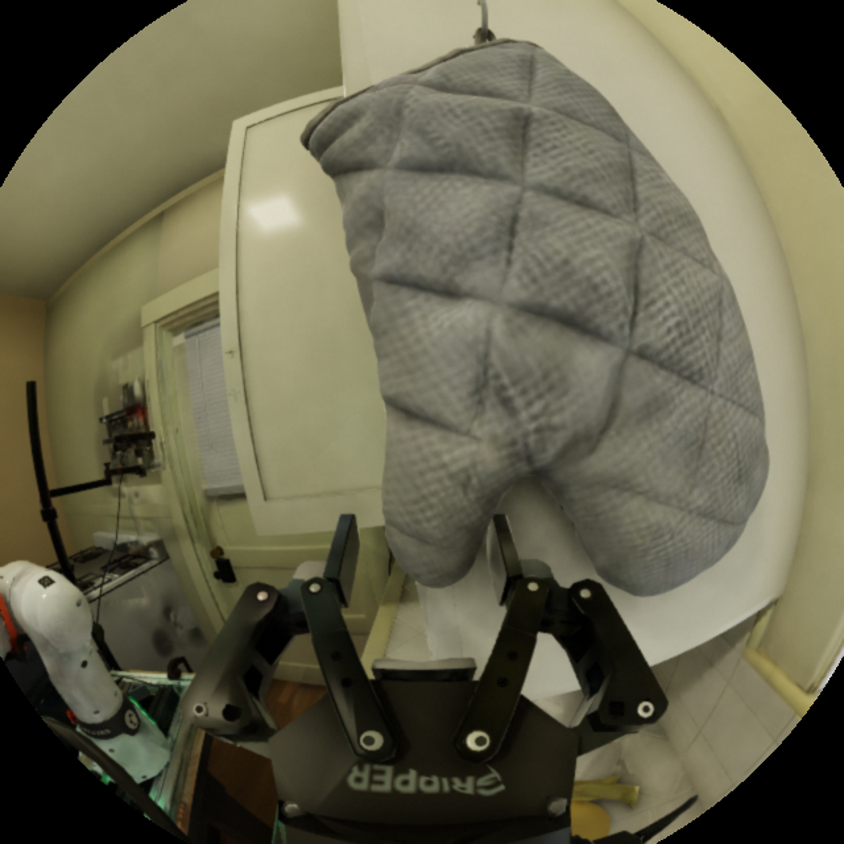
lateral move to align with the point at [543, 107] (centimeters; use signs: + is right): 5.1
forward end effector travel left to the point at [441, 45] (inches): 5.2
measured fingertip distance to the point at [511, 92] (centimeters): 20.0
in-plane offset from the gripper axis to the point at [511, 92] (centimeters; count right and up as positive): [3.7, 19.5]
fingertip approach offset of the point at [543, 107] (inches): 0.9
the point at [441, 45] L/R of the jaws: right
